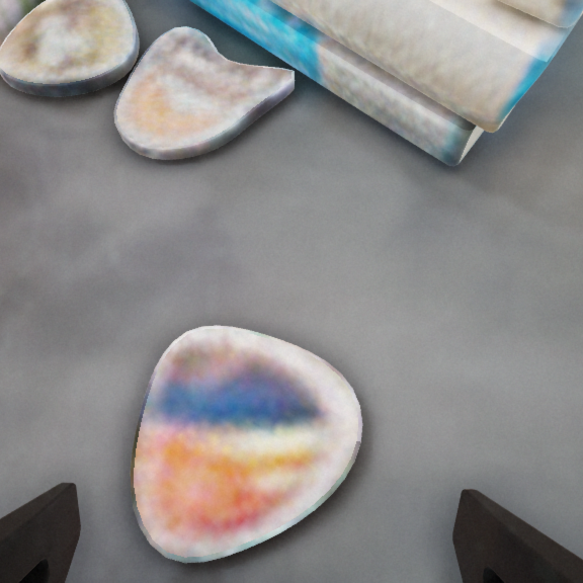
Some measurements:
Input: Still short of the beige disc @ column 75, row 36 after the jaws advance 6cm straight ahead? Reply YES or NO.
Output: YES
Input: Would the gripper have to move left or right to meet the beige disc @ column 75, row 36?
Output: Left.
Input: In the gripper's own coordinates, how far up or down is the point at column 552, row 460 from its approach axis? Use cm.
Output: Shift 1.1cm down.
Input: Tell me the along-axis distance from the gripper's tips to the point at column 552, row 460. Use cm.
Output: Still 3.1cm.
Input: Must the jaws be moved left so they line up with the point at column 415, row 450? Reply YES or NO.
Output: NO
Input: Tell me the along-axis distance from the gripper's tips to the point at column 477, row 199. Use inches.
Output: 3.7in more.
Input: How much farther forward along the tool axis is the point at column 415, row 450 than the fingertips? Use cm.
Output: 3.3cm in the pointing direction.
